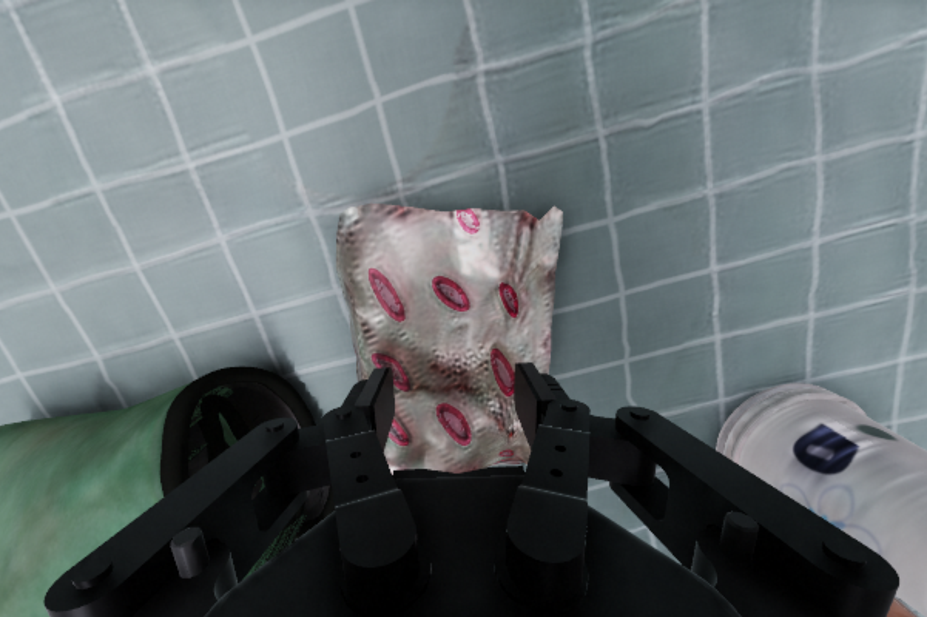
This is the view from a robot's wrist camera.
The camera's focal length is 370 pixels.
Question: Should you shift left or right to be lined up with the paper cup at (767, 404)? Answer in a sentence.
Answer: Horizontally, the paper cup at (767, 404) is offset from the gripper to the right.

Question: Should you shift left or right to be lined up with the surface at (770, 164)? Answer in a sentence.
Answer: Horizontally, the surface at (770, 164) is offset from the gripper to the right.

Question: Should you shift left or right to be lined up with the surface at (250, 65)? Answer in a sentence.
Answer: Horizontally, the surface at (250, 65) is offset from the gripper to the left.

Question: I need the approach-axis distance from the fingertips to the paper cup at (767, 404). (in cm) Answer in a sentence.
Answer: Looking down the gripper's axis, the fingertips are behind the paper cup at (767, 404) by 4.3 centimeters.

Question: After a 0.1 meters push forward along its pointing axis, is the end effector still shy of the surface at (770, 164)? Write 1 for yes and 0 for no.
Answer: 0

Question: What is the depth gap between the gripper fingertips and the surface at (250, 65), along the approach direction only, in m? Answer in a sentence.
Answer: The approach-axis offset between the TCP and the surface at (250, 65) is 0.053 meters.

